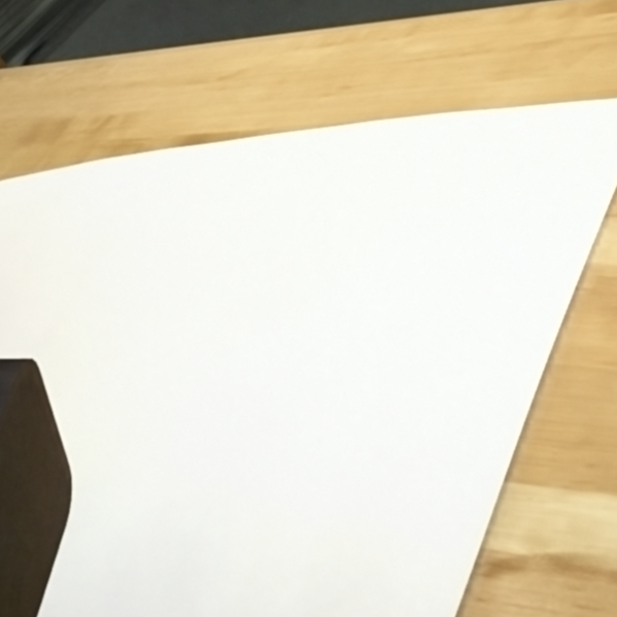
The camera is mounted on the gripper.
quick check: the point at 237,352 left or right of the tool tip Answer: The answer is left.
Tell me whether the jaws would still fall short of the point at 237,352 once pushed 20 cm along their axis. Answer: Yes.
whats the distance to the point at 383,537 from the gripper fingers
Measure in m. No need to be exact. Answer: About 0.32 m.
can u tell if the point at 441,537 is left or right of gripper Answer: From what I can see, left.
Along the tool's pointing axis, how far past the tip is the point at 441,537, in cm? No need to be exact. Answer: About 16 cm, forward only.
